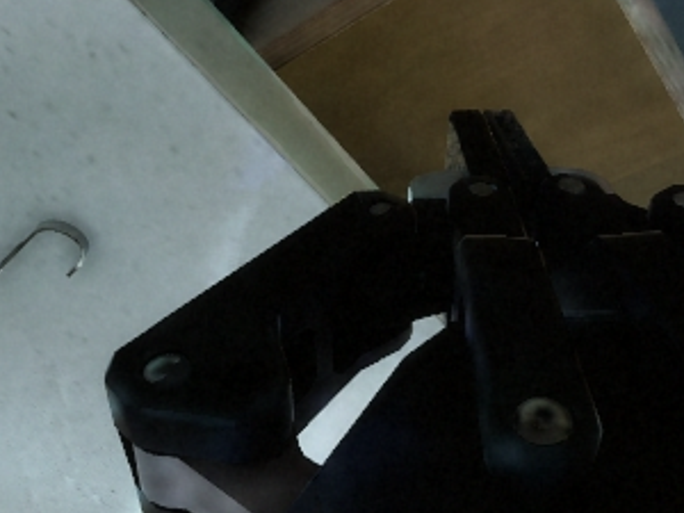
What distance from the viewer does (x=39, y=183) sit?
11.27 inches

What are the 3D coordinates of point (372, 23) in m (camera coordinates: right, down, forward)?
(0.017, -0.127, 0.380)

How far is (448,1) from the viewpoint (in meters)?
0.36

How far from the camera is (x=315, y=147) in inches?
10.98

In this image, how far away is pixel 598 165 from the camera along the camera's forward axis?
1.411 ft

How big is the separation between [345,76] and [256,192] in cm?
16.0

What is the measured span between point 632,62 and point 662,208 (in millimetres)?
289

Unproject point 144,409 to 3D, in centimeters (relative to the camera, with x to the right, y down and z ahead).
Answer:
(-2.3, 1.7, 8.7)

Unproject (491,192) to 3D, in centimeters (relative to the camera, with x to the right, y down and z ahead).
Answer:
(2.6, -1.2, 12.6)

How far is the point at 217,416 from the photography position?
85 mm

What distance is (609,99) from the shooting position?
0.40 metres

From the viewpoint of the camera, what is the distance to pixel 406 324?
0.13 m

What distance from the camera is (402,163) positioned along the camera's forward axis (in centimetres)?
45.0

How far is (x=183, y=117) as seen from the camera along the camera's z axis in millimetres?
251
